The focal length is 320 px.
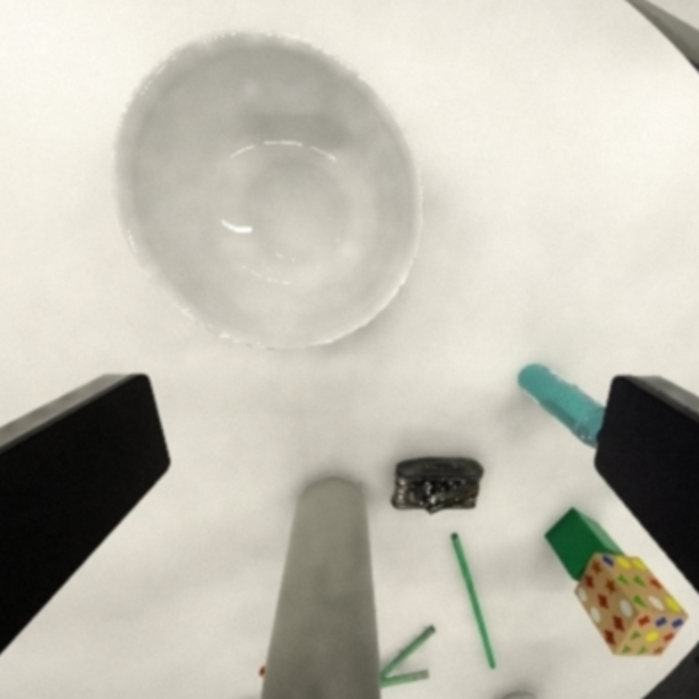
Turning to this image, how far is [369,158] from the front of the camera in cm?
19.5

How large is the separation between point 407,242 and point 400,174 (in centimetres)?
3.8

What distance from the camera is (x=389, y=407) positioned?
0.985ft

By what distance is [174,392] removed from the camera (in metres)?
0.293

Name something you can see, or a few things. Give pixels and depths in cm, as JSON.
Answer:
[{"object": "grey bottle", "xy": [320, 696], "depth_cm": 18.0}, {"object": "white bowl", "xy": [330, 180], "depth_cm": 22.2}, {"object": "turquoise bottle", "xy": [540, 387], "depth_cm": 25.6}, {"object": "green block", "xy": [581, 541], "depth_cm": 32.6}, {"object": "patterned cube", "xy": [643, 616], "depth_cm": 25.9}]

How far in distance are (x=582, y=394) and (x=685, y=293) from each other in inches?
6.64

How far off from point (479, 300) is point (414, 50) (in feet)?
0.618

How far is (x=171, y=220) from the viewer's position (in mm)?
195

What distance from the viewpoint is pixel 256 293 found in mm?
230

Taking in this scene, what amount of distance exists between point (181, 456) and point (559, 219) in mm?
389

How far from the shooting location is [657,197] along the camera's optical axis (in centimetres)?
22.9

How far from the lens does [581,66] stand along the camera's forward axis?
0.198m

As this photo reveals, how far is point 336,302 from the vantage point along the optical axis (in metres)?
0.222

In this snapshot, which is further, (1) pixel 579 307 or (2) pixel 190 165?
(1) pixel 579 307

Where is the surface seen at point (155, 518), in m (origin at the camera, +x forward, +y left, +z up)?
(0.340, 0.177, -0.156)

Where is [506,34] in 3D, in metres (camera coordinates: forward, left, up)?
(0.193, -0.110, 0.222)

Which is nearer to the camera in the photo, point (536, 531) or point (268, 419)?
point (268, 419)

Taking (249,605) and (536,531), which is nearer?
(536,531)
